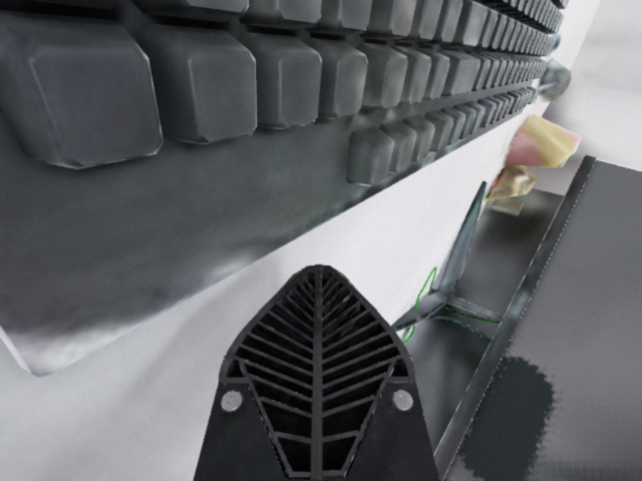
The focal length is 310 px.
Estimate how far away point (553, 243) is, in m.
0.434
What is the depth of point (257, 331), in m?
0.089
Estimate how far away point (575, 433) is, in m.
0.315
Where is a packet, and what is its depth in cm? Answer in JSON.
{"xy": [512, 175], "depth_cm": 57.0}
